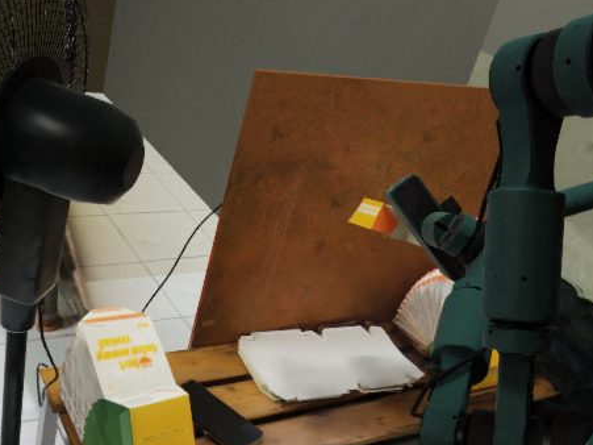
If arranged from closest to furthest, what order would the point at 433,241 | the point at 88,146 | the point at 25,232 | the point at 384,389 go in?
the point at 88,146 < the point at 25,232 < the point at 433,241 < the point at 384,389

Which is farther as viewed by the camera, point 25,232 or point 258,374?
point 258,374

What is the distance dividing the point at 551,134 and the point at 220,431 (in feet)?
2.48

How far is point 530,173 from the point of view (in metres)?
0.69

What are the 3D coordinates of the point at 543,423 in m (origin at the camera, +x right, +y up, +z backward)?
(0.211, -0.171, -0.675)

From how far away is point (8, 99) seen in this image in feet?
2.54

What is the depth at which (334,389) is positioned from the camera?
1403 mm

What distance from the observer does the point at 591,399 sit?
1.63 m

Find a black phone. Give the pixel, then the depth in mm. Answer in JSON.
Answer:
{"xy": [208, 412], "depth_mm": 1268}

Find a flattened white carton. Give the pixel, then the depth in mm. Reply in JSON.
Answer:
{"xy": [334, 375], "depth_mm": 1439}

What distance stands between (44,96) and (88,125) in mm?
57

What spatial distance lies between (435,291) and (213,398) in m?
0.50

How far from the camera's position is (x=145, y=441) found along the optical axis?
3.321ft

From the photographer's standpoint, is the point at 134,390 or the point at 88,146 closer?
the point at 88,146

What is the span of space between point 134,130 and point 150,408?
39.8 centimetres

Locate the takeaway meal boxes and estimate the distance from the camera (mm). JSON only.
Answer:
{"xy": [154, 415], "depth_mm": 1022}

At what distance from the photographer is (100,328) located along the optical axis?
3.545 ft

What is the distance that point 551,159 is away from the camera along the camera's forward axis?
701 mm

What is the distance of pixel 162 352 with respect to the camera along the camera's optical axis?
1.12m

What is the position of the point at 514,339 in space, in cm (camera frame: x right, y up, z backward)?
(18.5, -9.9, -67.3)
